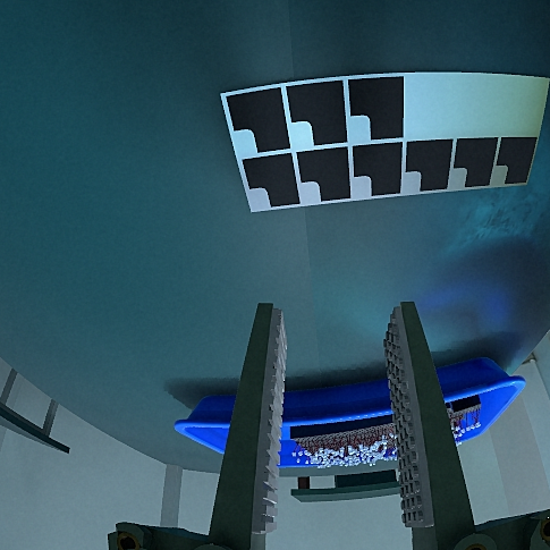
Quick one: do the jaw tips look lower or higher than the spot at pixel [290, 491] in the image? Higher
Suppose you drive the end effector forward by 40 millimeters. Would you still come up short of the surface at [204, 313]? Yes
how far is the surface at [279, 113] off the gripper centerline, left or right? Left: 22 millimeters
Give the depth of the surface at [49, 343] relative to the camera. 259 millimeters
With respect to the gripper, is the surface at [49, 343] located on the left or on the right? Left
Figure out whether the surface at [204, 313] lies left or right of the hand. Left
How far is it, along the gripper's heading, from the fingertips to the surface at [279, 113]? 66 millimeters
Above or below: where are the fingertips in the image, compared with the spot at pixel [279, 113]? Below
